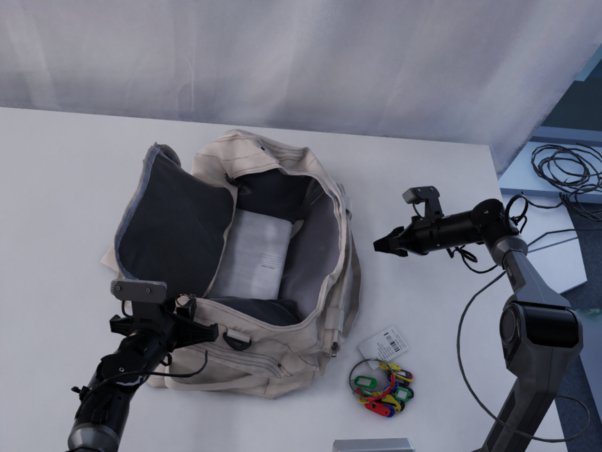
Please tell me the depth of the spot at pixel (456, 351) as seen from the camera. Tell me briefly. Looks like 127 cm.
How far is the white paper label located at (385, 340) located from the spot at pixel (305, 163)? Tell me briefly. About 37 cm.
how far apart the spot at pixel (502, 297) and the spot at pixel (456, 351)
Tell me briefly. Around 17 cm.
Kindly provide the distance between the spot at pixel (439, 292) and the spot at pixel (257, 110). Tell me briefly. Approximately 57 cm.
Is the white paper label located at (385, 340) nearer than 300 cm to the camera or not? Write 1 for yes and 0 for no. 1
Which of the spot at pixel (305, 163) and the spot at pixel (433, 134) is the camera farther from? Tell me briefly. The spot at pixel (433, 134) is deeper.
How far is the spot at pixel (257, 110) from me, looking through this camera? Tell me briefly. Around 148 cm.
